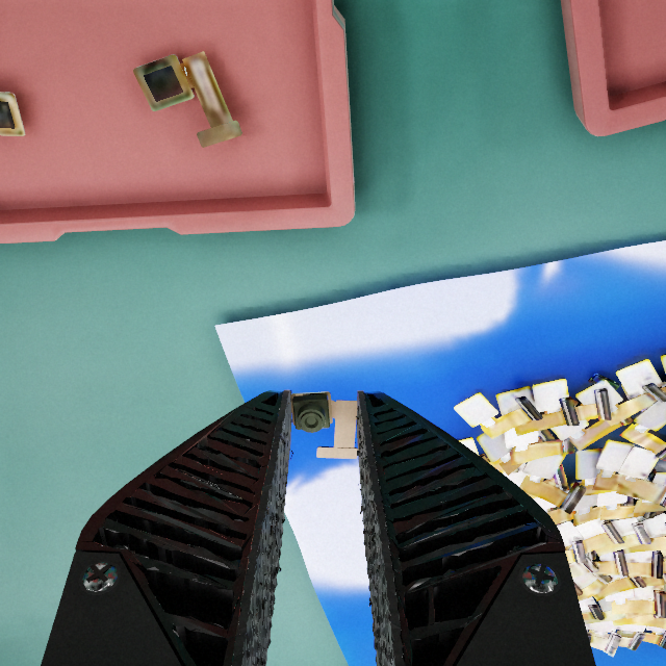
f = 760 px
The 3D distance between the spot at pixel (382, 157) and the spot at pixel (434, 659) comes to 96mm.
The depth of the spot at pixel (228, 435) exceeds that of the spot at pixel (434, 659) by 32mm.
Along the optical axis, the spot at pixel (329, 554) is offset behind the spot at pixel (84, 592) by 120mm.
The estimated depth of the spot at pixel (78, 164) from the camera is 154mm.
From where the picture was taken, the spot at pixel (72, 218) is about 156mm away.
